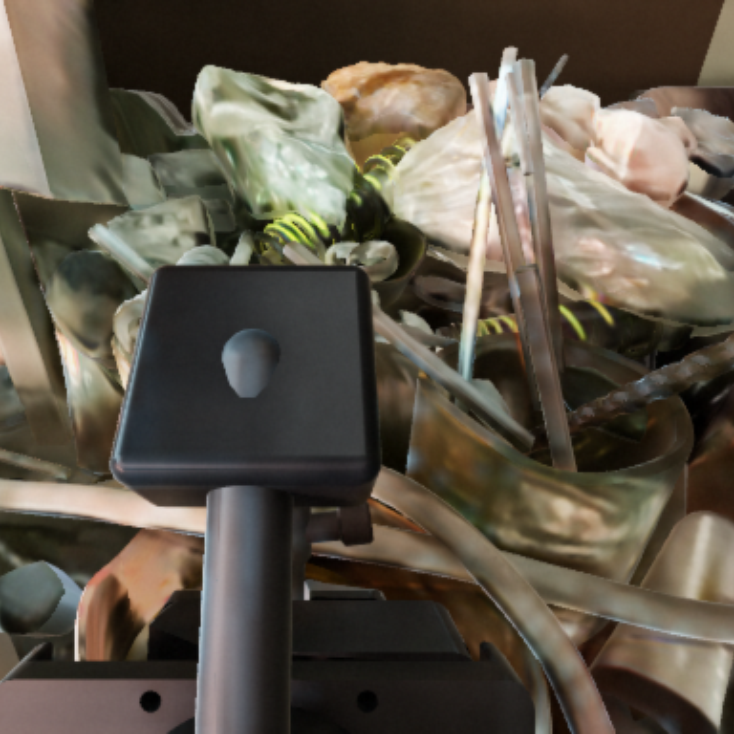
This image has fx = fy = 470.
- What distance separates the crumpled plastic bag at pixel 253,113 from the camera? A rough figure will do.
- about 36 cm
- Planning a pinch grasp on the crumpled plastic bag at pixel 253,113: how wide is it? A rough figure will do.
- about 13 cm
